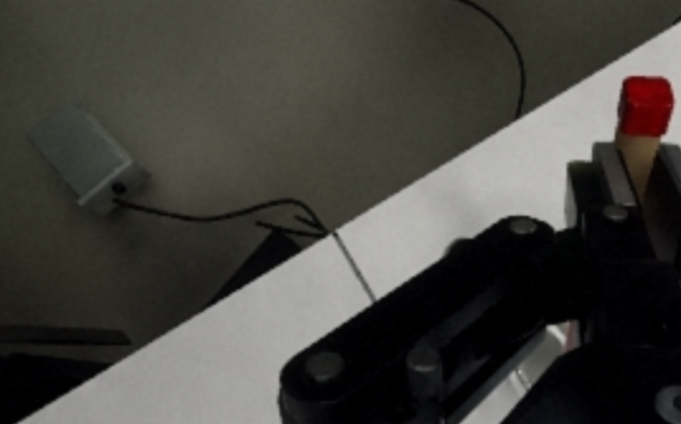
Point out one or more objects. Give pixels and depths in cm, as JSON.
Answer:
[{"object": "light grey box", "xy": [82, 166], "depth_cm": 123.4}]

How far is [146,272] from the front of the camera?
4.031 feet

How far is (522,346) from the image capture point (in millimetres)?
117

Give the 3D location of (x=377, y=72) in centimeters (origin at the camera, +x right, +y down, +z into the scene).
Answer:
(8.2, -26.6, 124.0)

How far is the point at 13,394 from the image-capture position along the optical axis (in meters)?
0.763

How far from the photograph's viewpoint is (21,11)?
1.462 m

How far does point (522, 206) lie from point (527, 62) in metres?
0.899

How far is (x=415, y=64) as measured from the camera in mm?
1227

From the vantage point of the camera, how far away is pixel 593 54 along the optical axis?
1.146m

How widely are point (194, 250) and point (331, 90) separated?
0.380 m

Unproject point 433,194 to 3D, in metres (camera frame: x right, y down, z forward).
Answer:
(0.057, -0.010, 0.373)

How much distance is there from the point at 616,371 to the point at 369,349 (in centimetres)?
3.4

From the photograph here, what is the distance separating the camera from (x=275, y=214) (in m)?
1.203

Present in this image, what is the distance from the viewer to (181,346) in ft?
1.257
